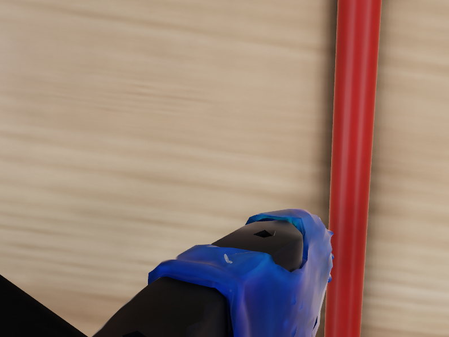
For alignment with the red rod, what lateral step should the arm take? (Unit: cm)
1.5 to the left

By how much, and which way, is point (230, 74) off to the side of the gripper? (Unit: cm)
3.8 to the left

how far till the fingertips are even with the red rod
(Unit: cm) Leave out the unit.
4.4

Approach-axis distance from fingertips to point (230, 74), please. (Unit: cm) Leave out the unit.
5.5

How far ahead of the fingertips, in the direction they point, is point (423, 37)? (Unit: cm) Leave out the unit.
5.7

